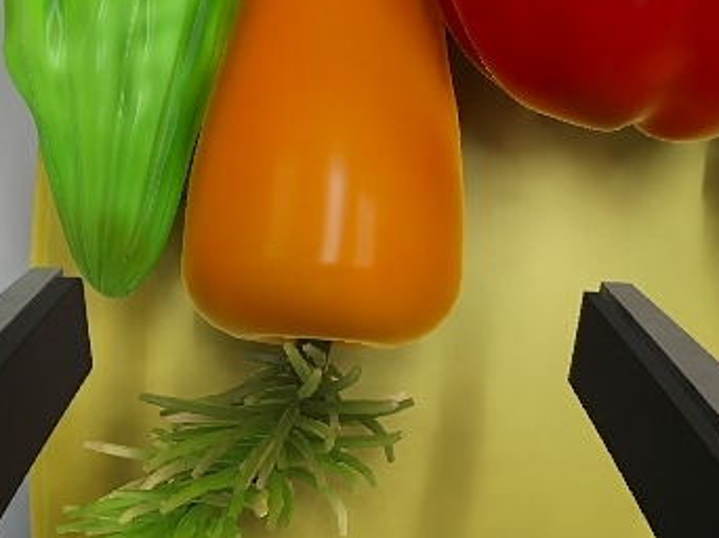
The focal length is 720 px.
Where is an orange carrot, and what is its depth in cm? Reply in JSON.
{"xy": [284, 177], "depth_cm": 9.9}
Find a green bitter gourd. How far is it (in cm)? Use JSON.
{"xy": [116, 49], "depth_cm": 9.9}
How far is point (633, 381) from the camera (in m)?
0.066
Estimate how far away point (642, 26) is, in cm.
8.1
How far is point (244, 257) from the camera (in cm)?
10.0
